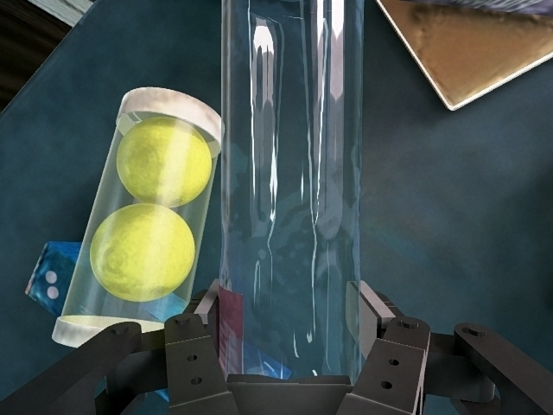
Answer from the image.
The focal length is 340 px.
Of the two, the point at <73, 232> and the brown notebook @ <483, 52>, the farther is the point at <73, 232>.
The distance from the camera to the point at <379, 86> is 239 mm.
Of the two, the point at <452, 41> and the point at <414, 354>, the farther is the point at <452, 41>.
